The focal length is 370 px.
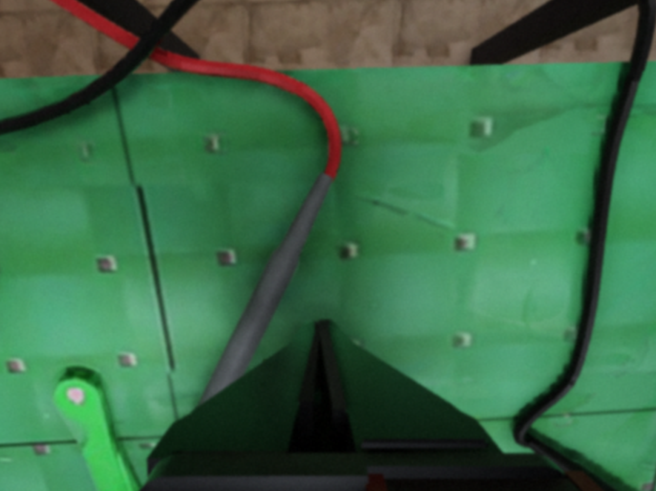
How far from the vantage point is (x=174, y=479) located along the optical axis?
48 mm

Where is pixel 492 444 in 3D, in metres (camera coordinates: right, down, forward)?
(0.025, 0.031, 0.058)

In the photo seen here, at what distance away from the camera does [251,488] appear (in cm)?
4.9

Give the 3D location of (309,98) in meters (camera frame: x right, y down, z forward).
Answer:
(-0.006, -0.045, 0.115)

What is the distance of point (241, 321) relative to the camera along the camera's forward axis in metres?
0.126

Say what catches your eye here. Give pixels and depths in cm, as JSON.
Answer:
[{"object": "green folding knife", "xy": [109, 481], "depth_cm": 14.6}, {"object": "grey multimeter probe", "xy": [292, 240], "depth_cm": 12.1}]

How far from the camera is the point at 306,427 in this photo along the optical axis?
71 mm

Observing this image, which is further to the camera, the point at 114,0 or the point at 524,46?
the point at 524,46

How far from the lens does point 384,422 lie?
0.064 metres

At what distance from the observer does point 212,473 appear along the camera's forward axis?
0.161ft

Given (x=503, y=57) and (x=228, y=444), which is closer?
(x=228, y=444)

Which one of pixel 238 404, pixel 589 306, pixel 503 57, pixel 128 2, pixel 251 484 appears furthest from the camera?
pixel 503 57

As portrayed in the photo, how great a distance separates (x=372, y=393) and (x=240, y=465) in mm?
32

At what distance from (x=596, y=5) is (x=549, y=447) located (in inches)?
21.09

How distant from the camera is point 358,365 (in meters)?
0.089

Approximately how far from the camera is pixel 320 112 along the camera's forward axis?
11.6 centimetres

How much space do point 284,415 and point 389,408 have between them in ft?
0.063

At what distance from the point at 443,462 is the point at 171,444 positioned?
41 millimetres
